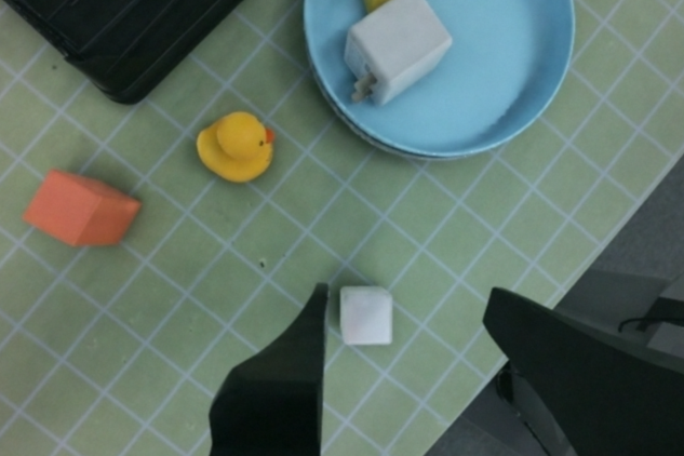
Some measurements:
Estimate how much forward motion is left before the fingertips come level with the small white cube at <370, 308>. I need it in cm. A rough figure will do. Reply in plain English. The forward offset of the small white cube at <370, 308> from the gripper's fingertips along the gripper's pointing direction is 4 cm.
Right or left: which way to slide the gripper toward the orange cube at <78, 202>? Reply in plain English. To bring the tool in line with the orange cube at <78, 202>, nudge it left.
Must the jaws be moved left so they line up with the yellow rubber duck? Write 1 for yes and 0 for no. 1
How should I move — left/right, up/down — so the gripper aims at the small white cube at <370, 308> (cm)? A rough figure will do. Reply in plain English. For a straight-on approach to the small white cube at <370, 308>, shift the end effector 1 cm left and 3 cm down.
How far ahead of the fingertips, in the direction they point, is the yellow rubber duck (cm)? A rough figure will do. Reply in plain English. Along the tool axis, the yellow rubber duck sits beyond the tool tip by 6 cm.
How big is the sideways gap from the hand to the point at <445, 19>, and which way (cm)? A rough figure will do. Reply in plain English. The side offset from the fingertips to the point at <445, 19> works out to 5 cm right.
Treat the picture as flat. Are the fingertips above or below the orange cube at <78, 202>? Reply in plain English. In the picture, the fingertips are below the orange cube at <78, 202>.
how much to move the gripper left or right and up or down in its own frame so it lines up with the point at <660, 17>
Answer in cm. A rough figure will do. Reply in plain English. Aligning the claw with the point at <660, 17> in the tool frame takes 24 cm right and 17 cm up.
